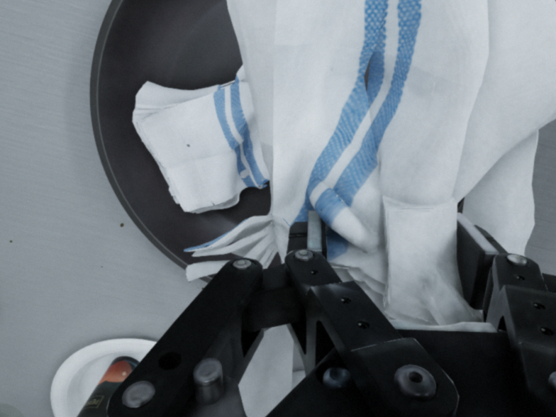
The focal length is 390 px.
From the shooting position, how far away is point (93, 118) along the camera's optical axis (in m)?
0.308

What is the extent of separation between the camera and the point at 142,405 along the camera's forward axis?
70mm

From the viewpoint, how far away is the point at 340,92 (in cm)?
17.5

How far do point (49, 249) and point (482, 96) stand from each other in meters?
0.436

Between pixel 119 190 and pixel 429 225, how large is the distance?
0.272 meters

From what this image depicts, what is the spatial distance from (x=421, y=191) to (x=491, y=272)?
0.035 m

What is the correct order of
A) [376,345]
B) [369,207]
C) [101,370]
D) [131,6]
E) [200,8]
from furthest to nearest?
[101,370], [200,8], [131,6], [369,207], [376,345]

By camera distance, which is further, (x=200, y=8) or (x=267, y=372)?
(x=267, y=372)

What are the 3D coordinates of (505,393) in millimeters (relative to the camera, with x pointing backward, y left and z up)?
(-73, -43, -35)

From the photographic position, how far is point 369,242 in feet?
0.463

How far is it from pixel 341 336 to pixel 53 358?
515 millimetres

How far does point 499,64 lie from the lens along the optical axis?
13.0 cm

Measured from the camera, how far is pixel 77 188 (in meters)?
0.393

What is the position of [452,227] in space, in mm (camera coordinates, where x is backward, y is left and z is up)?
(-137, -63, -7)

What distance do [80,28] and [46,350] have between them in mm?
371

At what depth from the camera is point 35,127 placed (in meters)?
0.373

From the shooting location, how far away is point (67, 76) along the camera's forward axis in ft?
1.158

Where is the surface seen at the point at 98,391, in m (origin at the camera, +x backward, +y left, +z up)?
(-0.419, 0.190, -0.194)

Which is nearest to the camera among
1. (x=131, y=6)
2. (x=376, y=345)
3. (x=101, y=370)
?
(x=376, y=345)

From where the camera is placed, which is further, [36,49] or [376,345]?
[36,49]

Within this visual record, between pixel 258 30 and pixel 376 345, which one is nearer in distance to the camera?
pixel 376 345

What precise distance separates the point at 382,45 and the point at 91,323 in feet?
1.456

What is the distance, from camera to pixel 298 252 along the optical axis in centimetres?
11.8
